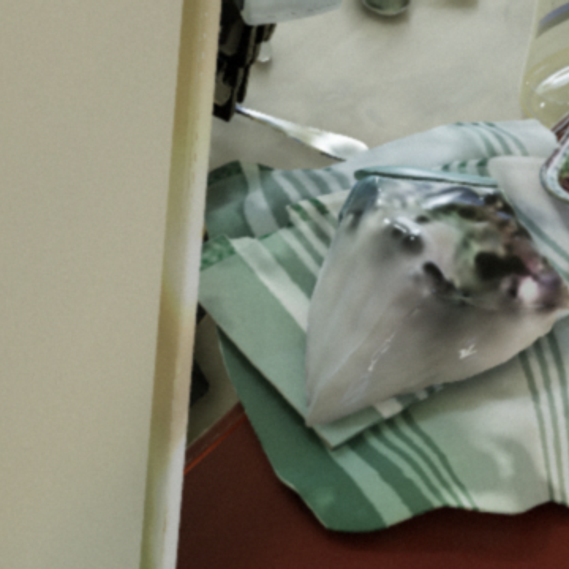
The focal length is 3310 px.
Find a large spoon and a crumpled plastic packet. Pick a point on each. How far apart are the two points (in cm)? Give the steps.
Large spoon: pixel (312, 139), depth: about 222.8 cm
Crumpled plastic packet: pixel (444, 294), depth: about 190.1 cm
Difference across the image: about 13.0 cm
Depth difference = 222.8 - 190.1 = 32.7 cm
Straight-line distance = sqrt(difference across the image^2 + depth difference^2) = sqrt(13.0^2 + 32.7^2) = 35.2 cm
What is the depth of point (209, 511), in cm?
185.6
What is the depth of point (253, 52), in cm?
221.2
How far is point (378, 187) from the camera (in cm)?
193.8
